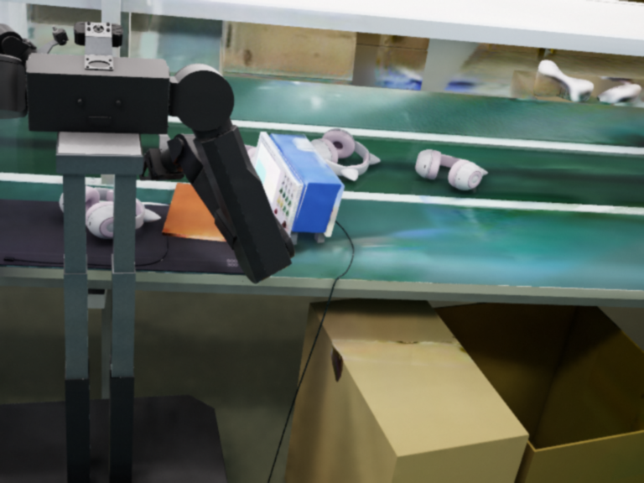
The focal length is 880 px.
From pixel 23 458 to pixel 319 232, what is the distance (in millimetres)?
901

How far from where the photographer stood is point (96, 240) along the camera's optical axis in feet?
6.720

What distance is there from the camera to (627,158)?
290.8cm

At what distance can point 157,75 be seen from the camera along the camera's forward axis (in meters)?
1.675

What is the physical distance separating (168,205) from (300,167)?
373 millimetres

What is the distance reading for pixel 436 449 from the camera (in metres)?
1.800

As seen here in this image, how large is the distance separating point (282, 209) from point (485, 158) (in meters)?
0.909

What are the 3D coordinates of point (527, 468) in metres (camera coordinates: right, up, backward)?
(0.449, -0.497, -1.924)

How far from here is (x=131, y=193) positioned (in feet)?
5.501

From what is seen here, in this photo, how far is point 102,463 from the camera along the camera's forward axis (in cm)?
214.1

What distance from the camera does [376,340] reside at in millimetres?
2100

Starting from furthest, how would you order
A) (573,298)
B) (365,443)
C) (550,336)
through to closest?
(550,336), (573,298), (365,443)

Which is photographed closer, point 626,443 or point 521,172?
point 626,443

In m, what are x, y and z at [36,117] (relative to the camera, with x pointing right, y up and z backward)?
(-0.536, 0.232, -1.649)

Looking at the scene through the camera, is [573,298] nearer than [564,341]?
Yes

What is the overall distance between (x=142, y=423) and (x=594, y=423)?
1.249 m

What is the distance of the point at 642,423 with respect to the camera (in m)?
2.290
